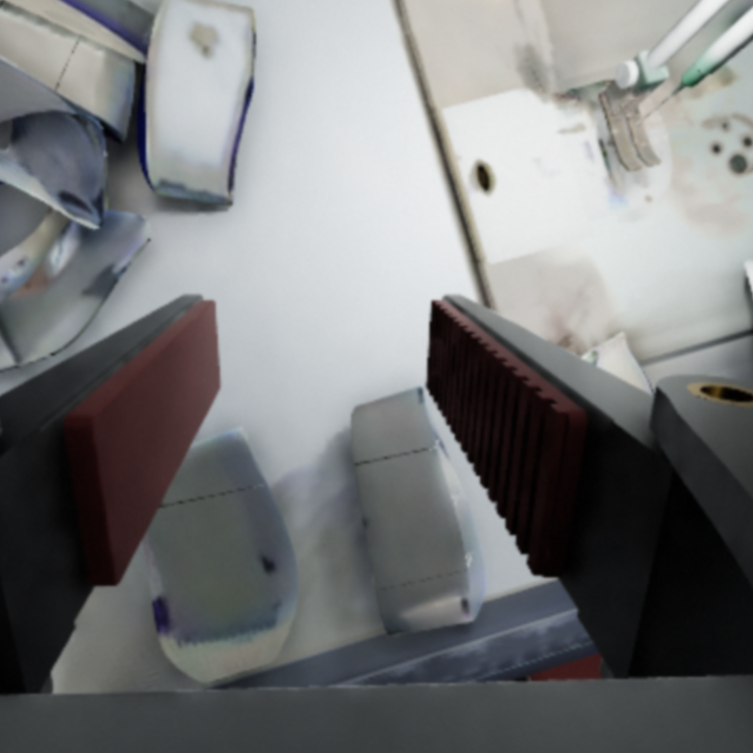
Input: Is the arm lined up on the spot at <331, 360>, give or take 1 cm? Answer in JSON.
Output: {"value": false}
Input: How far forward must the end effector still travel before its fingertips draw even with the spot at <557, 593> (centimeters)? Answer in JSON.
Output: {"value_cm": 5.6}
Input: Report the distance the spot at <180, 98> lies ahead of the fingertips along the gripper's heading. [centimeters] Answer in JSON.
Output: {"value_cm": 9.6}
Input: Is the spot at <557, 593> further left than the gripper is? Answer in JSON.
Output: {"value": false}
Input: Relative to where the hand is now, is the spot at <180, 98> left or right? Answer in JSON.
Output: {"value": "left"}
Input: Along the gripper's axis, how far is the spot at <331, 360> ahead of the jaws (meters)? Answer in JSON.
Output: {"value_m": 0.090}
